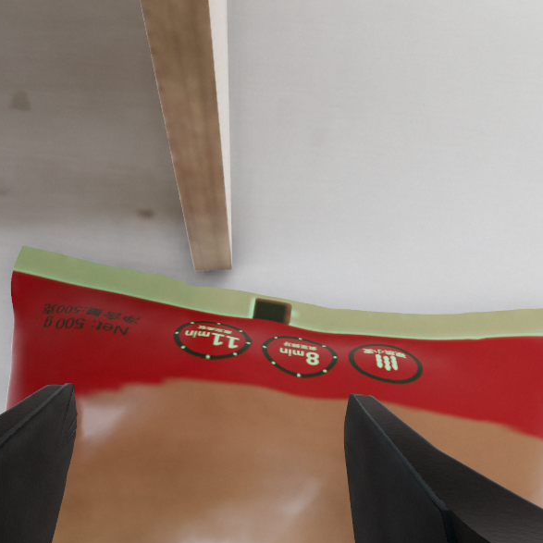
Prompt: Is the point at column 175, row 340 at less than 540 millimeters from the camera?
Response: Yes.

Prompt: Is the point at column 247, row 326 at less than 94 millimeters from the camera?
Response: No.

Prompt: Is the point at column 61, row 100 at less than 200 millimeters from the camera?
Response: No.

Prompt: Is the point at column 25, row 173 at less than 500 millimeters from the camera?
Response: Yes.

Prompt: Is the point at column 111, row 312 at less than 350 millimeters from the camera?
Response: Yes.

